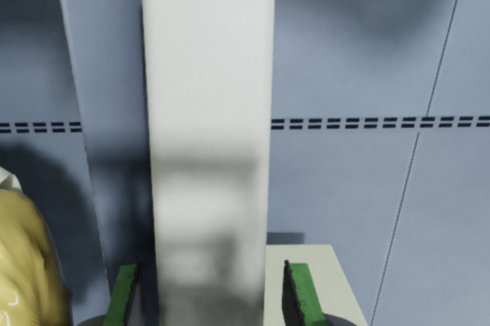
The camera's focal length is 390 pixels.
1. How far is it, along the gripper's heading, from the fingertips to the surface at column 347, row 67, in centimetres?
Roughly 37.5 cm
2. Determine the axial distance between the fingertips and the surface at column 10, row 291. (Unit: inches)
Roughly 2.7 in
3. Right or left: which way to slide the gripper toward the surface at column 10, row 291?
Left
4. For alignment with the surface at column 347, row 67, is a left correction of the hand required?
No
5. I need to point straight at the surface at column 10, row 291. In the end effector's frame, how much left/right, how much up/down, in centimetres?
Left 12.9 cm; down 6.7 cm
